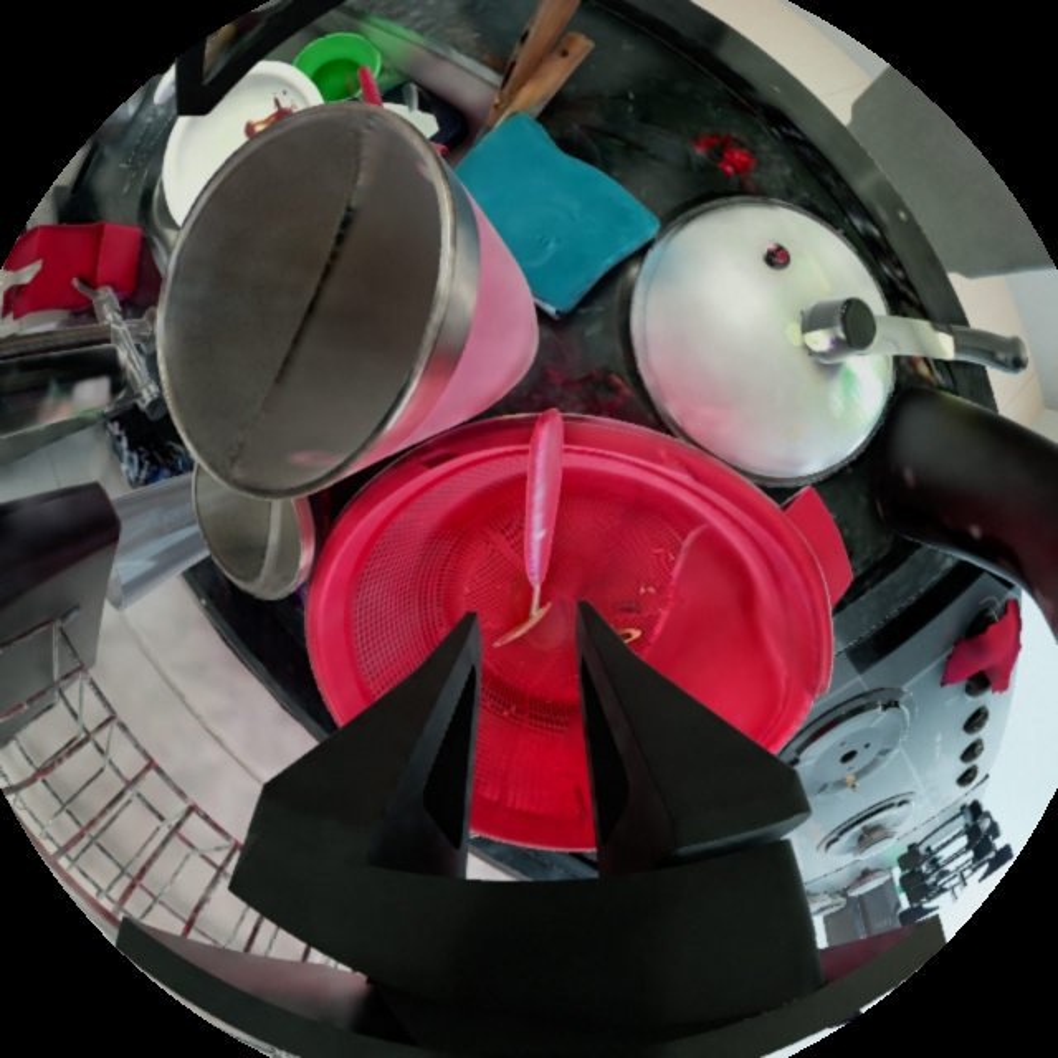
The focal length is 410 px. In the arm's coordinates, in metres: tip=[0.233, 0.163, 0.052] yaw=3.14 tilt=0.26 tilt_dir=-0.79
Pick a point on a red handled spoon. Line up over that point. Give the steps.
Red handled spoon: at (544, 437)
Spot straight below the gripper: (570, 496)
Error right in the picture ≈ 0.002 m
Error up in the picture ≈ 0.048 m
Picture right, in the arm's axes = (cos(yaw), sin(yaw)) = (cos(3.14), sin(3.14)) = (-1.000, 0.002)
Picture up, in the arm's axes = (-sin(yaw), cos(yaw)) = (-0.002, -1.000)
Move = error right × picture right + error up × picture up = 0.002 × (-1.000, 0.002) + 0.048 × (-0.002, -1.000) = (-0.002, -0.048) m
New position = tip + move = (0.233, 0.163) + (-0.002, -0.048) = (0.231, 0.115) m
Length of the move = √((-0.002)² + (-0.048)²) = 0.048 m
Lined up to begin with (within 0.02 m)? 0.048 ≥ 0.02, so no
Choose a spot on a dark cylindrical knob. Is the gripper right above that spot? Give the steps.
Dark cylindrical knob: at (822, 338)
Spot straight below the gripper: (570, 496)
Error right in the picture ≈ 0.123 m
Error up in the picture ≈ 0.094 m
Picture right, in the arm's axes = (cos(yaw), sin(yaw)) = (cos(3.14), sin(3.14)) = (-1.000, 0.002)
Picture up, in the arm's axes = (-sin(yaw), cos(yaw)) = (-0.002, -1.000)
Move = error right × picture right + error up × picture up = 0.123 × (-1.000, 0.002) + 0.094 × (-0.002, -1.000) = (-0.123, -0.094) m
New position = tip + move = (0.233, 0.163) + (-0.123, -0.094) = (0.110, 0.069) m
Length of the move = √((-0.123)² + (-0.094)²) = 0.155 m
Lined up (within 0.02 m)? 0.155 ≥ 0.02, so no
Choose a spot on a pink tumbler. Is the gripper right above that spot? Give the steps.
Pink tumbler: at (334, 300)
Spot straight below the gripper: (570, 496)
Error right in the picture ≈ -0.082 m
Error up in the picture ≈ 0.105 m
Picture right, in the arm's axes = (cos(yaw), sin(yaw)) = (cos(3.14), sin(3.14)) = (-1.000, 0.002)
Picture up, in the arm's axes = (-sin(yaw), cos(yaw)) = (-0.002, -1.000)
Move = error right × picture right + error up × picture up = -0.082 × (-1.000, 0.002) + 0.105 × (-0.002, -1.000) = (0.082, -0.105) m
New position = tip + move = (0.233, 0.163) + (0.082, -0.105) = (0.315, 0.058) m
Length of the move = √(0.082² + (-0.105)²) = 0.133 m
Lined up (within 0.02 m)? 0.133 ≥ 0.02, so no
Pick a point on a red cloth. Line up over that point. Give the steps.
Red cloth: at (956, 667)
Spot straight below the gripper: (570, 496)
Error right in the picture ≈ 0.339 m
Error up in the picture ≈ -0.119 m
Picture right, in the arm's axes = (cos(yaw), sin(yaw)) = (cos(3.14), sin(3.14)) = (-1.000, 0.002)
Picture up, in the arm's axes = (-sin(yaw), cos(yaw)) = (-0.002, -1.000)
Move = error right × picture right + error up × picture up = 0.339 × (-1.000, 0.002) + (-0.119) × (-0.002, -1.000) = (-0.339, 0.120) m
New position = tip + move = (0.233, 0.163) + (-0.339, 0.120) = (-0.106, 0.283) m
Length of the move = √((-0.339)² + 0.120²) = 0.360 m
Lined up to begin with (within 0.02 m)? 0.360 ≥ 0.02, so no
